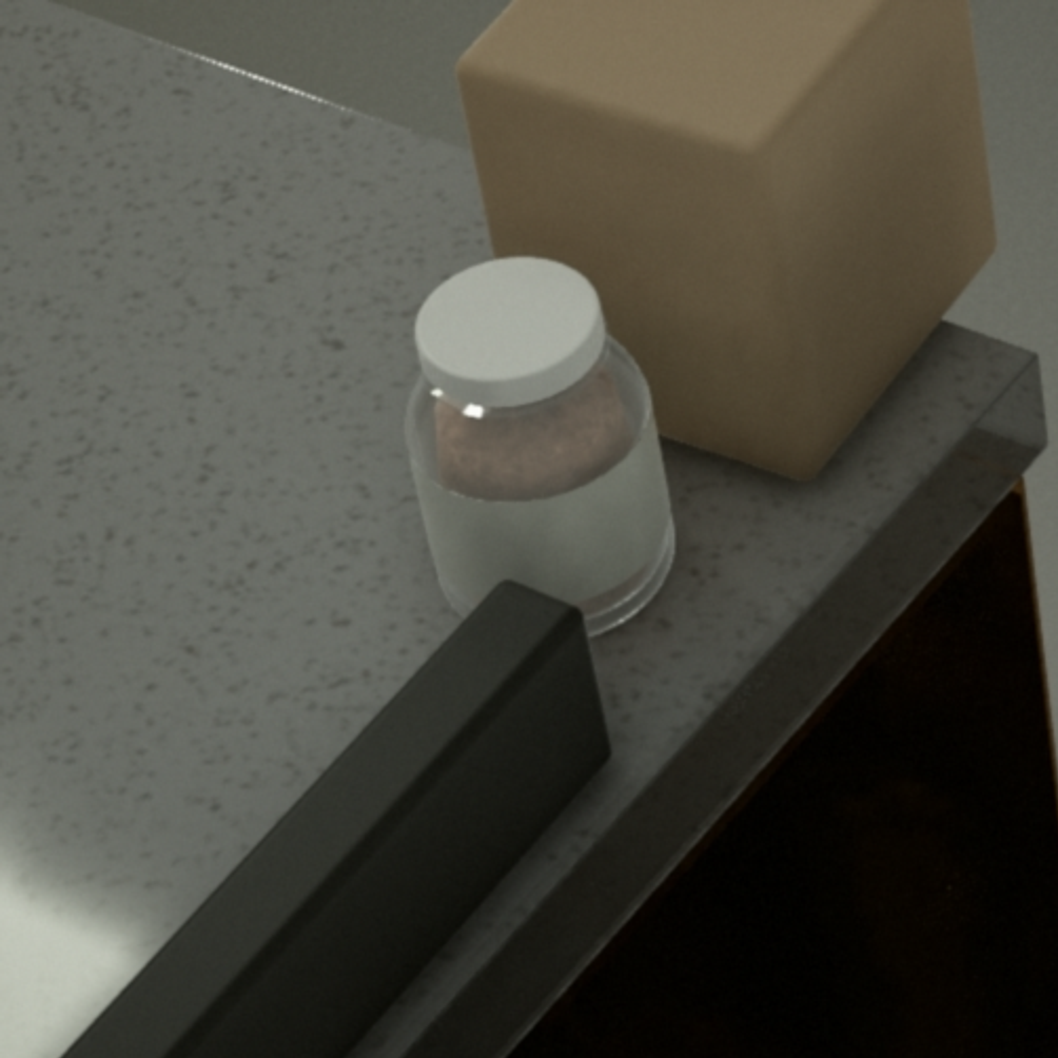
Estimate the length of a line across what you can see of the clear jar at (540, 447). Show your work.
Real size ≈ 5.9 cm
Edges: (413, 471), (655, 427)
Size in the image = sqrt((655 - 413)^2 + (471 - 427)^2) = 246 px
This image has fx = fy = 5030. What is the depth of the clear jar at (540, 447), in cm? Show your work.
Depth = focal length * real size / size in the image = 5030 * 5.9 / 246 = 120.6 cm
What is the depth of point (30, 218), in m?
1.387
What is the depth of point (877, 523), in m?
1.259
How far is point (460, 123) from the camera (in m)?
2.769
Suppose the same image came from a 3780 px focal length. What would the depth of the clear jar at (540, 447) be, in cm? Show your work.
Depth = focal length * real size / size in the image = 3780 * 5.9 / 246 = 90.7 cm
